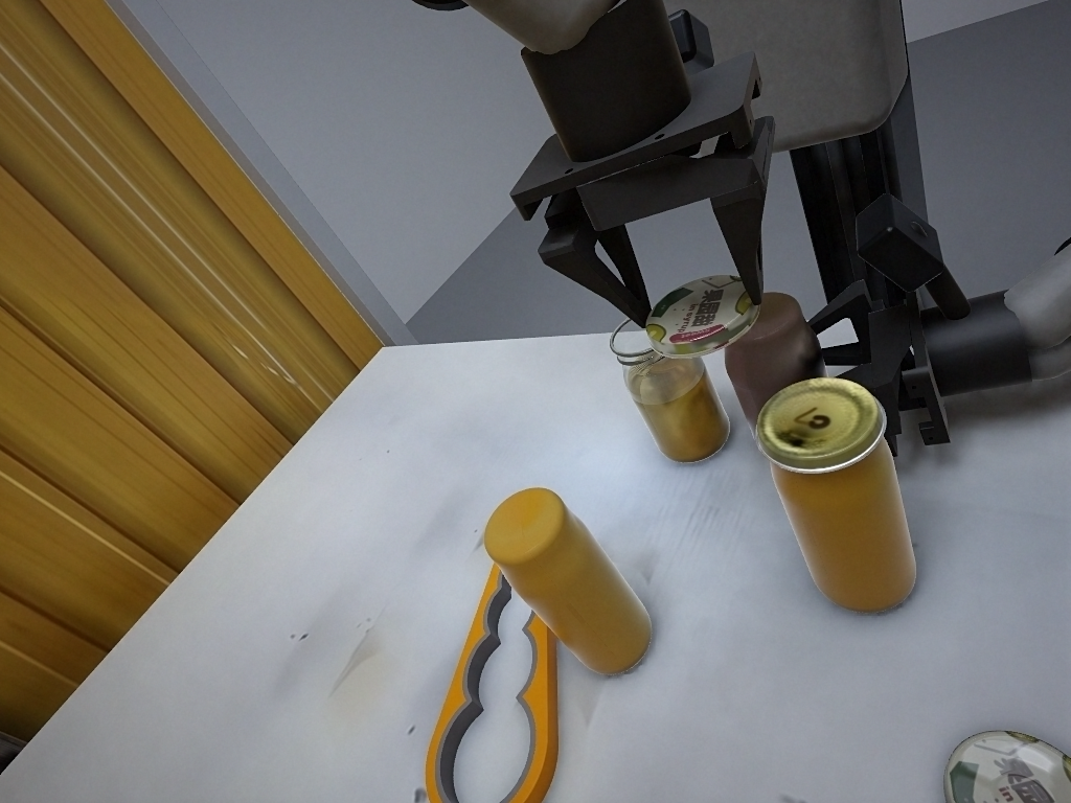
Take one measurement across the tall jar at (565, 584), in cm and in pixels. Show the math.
Real size ~ 5.5 cm
Endpoints: (532, 610), (606, 555)
Size in pixels = sqrt((606 - 532)**2 + (610 - 555)**2) = 92 px
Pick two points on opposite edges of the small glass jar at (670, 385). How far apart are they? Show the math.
Real size ~ 6.1 cm
Endpoints: (635, 404), (706, 368)
Size in pixels = sqrt((706 - 635)**2 + (404 - 368)**2) = 80 px
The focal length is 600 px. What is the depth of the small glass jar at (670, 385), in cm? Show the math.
Depth = focal length * real size / size in pixels = 600 * 6.1 / 80 = 45.8 cm
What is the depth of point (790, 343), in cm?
38.8
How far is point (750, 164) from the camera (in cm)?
22.2
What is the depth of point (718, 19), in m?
0.488
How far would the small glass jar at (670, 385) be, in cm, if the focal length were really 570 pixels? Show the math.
Depth = focal length * real size / size in pixels = 570 * 6.1 / 80 = 43.5 cm
